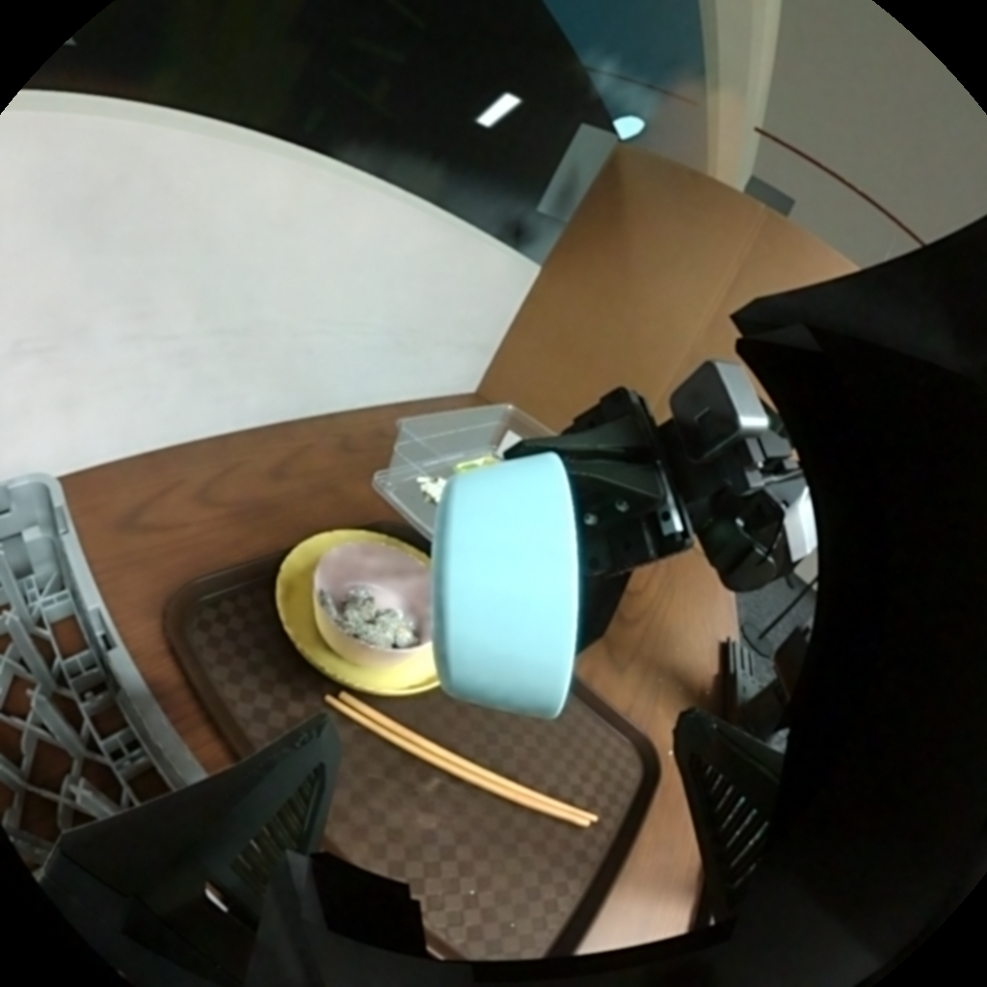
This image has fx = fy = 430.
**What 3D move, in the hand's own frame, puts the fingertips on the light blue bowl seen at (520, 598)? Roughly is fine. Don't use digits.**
Right by zero centimetres / up by two centimetres / forward by four centimetres.

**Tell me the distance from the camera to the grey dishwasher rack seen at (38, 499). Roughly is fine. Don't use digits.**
Eighteen centimetres.

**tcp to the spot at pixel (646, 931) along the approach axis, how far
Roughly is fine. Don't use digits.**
Two centimetres.

